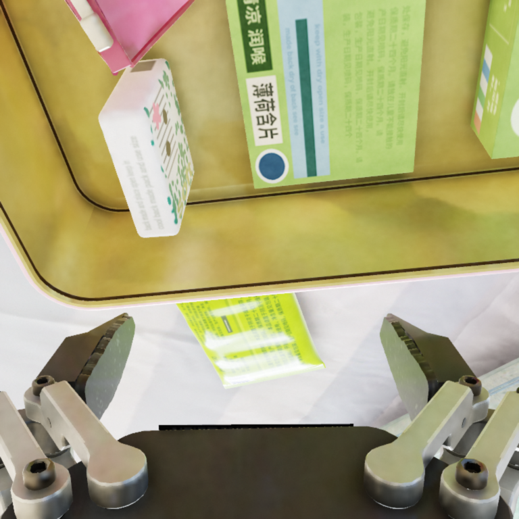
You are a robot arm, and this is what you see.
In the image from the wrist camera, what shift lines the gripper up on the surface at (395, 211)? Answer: 63 millimetres to the right, 28 millimetres up
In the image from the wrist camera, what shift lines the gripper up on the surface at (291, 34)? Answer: 12 millimetres to the right, 100 millimetres up
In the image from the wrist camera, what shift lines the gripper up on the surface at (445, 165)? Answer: 90 millimetres to the right, 46 millimetres up
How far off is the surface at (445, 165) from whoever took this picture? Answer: 261 millimetres
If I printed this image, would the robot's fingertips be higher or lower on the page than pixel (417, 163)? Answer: lower
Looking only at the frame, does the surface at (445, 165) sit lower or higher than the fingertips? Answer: higher
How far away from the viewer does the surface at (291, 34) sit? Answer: 196 millimetres
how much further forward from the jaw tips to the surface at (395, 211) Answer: 49 millimetres
